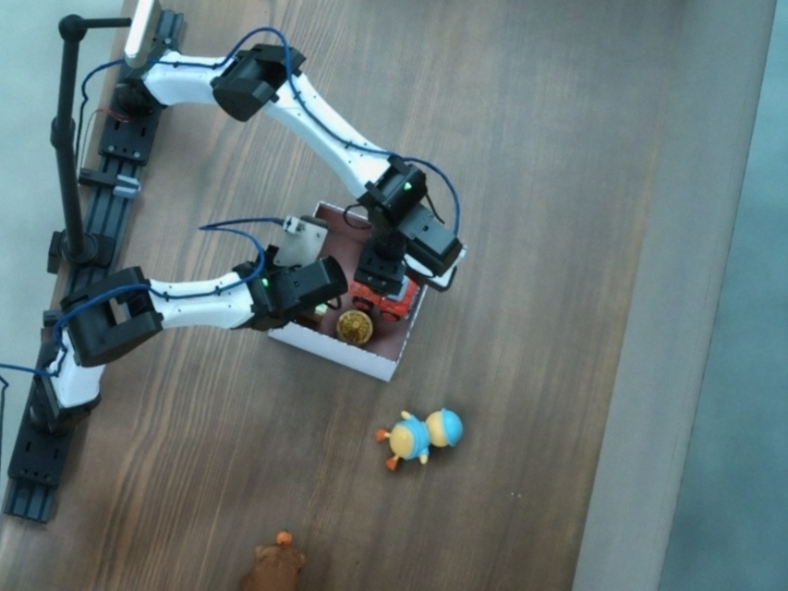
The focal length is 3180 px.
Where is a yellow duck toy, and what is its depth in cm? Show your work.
Location: (405, 434)
Edges: (392, 450), (453, 413)
Size in pixels = √((453 − 392)² + (450 − 413)²) = 71 px
True size ≈ 10.1 cm
Distance from the camera = focal length × true size / size in pixels = 3180 × 10.1 / 71 = 452.4 cm
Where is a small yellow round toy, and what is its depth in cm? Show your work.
Location: (356, 326)
Edges: (337, 322), (371, 333)
Size in pixels = √((371 − 337)² + (333 − 322)²) = 36 px
True size ≈ 5.1 cm
Distance from the camera = focal length × true size / size in pixels = 3180 × 5.1 / 36 = 450.5 cm
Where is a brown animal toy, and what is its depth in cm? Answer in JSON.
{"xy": [280, 561], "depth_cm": 438.9}
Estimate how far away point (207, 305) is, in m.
4.16
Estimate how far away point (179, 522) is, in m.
4.47
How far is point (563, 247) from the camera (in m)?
4.66
